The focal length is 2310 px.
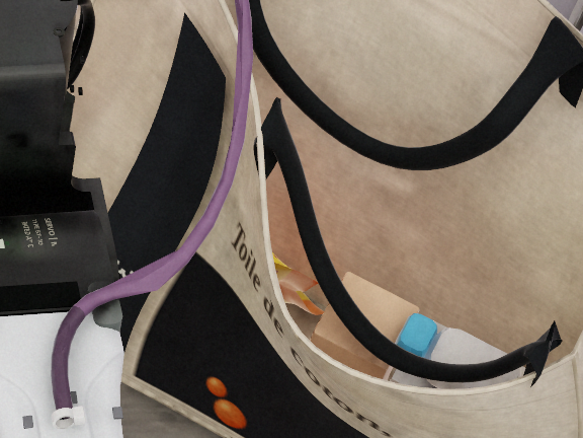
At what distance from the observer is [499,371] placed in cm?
104.0

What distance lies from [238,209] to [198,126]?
0.045 m

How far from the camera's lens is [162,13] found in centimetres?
111.7

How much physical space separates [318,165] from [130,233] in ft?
0.367

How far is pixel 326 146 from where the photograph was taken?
1.202 m

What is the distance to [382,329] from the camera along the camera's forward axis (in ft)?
3.728

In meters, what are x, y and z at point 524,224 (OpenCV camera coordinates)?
(0.118, 0.003, 1.171)

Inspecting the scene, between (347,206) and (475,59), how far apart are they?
0.423ft

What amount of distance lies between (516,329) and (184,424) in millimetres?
183

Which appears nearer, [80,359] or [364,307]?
[80,359]

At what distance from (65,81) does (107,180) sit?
25.9 cm

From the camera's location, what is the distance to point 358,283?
1148 mm

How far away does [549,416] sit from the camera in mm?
1055

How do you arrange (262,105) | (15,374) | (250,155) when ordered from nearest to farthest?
(15,374) < (250,155) < (262,105)

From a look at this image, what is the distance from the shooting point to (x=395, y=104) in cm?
116.8

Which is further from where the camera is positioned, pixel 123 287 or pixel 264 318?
pixel 264 318

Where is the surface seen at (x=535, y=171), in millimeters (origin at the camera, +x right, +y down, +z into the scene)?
(122, -23, 1150)

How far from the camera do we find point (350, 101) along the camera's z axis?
3.868 feet

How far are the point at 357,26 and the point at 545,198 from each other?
127 millimetres

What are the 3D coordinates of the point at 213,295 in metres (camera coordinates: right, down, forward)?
(-0.039, 0.038, 1.156)

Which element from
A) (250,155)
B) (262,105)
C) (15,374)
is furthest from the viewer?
(262,105)

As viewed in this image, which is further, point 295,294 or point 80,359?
point 295,294

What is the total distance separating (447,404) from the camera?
1.022m
